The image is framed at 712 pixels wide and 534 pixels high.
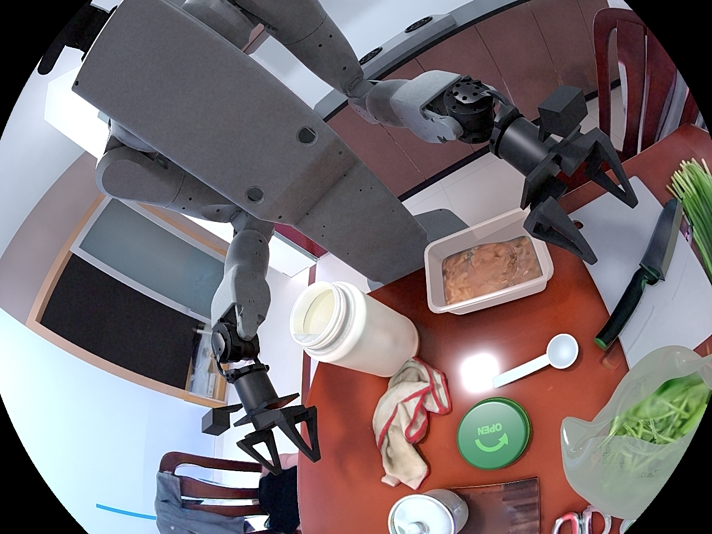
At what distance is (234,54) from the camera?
23.1 cm

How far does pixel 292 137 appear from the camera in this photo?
332mm

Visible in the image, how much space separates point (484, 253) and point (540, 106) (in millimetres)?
287

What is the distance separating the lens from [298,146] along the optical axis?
1.127 ft

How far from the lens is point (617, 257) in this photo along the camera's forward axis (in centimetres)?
24.7

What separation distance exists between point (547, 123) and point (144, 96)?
1.507 ft

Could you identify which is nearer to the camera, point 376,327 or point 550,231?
point 550,231

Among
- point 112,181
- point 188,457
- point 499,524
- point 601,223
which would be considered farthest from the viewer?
point 188,457

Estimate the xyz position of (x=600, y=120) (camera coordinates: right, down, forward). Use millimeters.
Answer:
(818, -489, 493)

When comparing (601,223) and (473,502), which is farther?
(601,223)

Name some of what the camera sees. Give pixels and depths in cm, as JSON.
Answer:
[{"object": "plastic container", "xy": [505, 228], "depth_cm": 36.8}, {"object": "white tub", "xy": [336, 336], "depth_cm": 32.2}, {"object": "black knife", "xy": [622, 309], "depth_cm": 21.0}, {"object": "beige tea towel", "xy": [395, 415], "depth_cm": 37.4}, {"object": "wooden chair", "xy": [605, 112], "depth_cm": 45.2}]

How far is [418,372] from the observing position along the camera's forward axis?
382 millimetres

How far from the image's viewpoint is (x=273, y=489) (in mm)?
714

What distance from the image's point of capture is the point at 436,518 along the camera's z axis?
19.8 cm

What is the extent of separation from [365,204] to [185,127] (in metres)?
0.355

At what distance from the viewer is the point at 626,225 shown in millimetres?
246

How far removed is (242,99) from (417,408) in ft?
1.676

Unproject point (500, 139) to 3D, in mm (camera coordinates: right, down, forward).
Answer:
(155, -137, 227)
